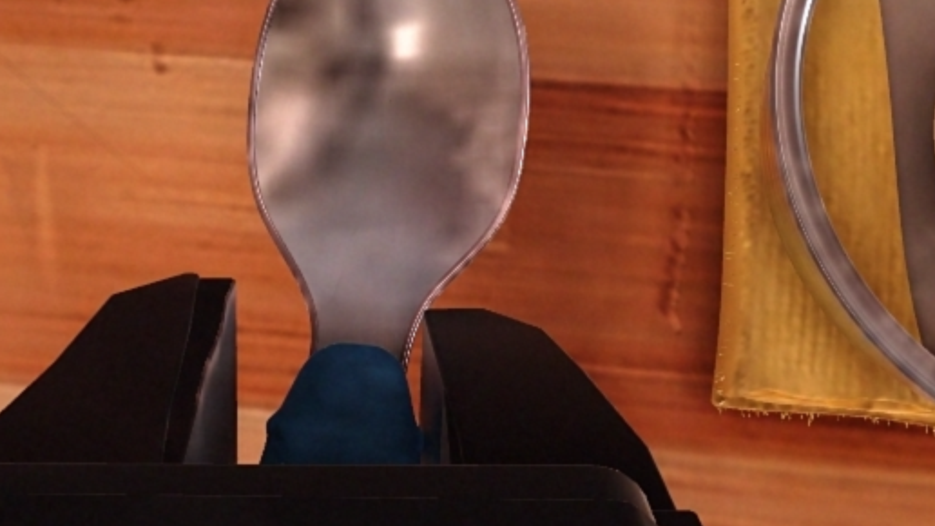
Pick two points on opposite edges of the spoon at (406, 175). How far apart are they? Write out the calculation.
Real size: about 3.0 cm
Edges: (250, 175), (519, 175)
Size in the image = 519 - 250 = 269 px
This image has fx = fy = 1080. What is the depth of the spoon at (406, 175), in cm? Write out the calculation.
Distance from the camera = focal length * real size / size in the image = 1080 * 3.0 / 269 = 12.0 cm
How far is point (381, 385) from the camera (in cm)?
10.8
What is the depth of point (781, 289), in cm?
16.4
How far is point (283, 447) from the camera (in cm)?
10.6
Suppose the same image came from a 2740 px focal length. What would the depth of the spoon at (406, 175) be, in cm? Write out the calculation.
Distance from the camera = focal length * real size / size in the image = 2740 * 3.0 / 269 = 30.6 cm
